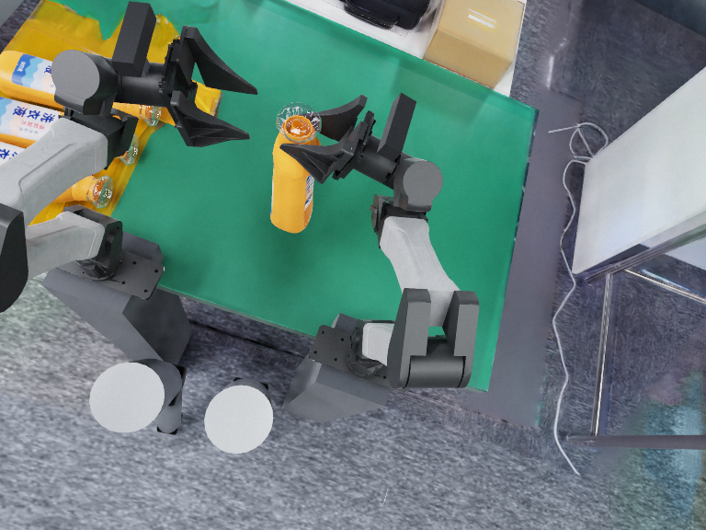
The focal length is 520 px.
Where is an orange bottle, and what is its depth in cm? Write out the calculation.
Pixel: (299, 195)
Endpoints: (272, 181), (313, 183)
Size in pixels = √((313 − 272)² + (183 − 181)²) = 41 px
Physical size ≈ 6.8 cm
Distance = focal length × physical size / size in pixels = 520 × 6.8 / 41 = 86.2 cm
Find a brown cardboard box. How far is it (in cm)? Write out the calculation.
Pixel: (466, 28)
Endpoints: (432, 23), (516, 47)
Size in pixels = √((516 − 432)² + (47 − 23)²) = 87 px
Physical size ≈ 23.5 cm
Distance = focal length × physical size / size in pixels = 520 × 23.5 / 87 = 140.5 cm
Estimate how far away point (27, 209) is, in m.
0.579
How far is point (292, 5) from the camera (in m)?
1.314
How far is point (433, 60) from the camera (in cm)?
137.9
